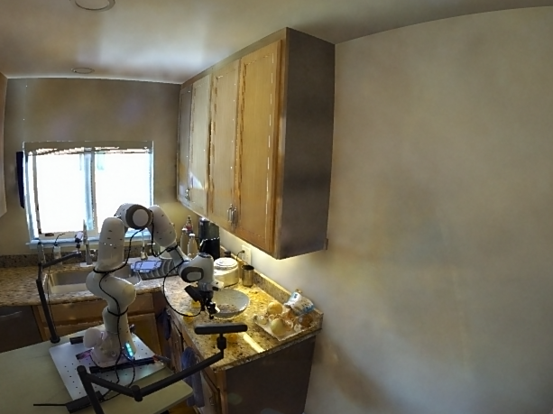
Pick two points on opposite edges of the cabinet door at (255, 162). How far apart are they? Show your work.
Physical size ≈ 94.3 cm
Opposite edges: (252, 243), (261, 48)
Size in pixels = √((261 - 252)² + (243 - 48)²) = 195 px
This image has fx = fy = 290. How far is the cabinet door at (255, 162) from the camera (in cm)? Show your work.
Depth = focal length · physical size / size in pixels = 290 · 94.3 / 195 = 140.2 cm
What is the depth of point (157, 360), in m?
1.078
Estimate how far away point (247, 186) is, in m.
1.440
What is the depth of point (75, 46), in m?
1.200
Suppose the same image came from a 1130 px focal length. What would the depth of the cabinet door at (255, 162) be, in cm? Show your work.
Depth = focal length · physical size / size in pixels = 1130 · 94.3 / 195 = 546.5 cm
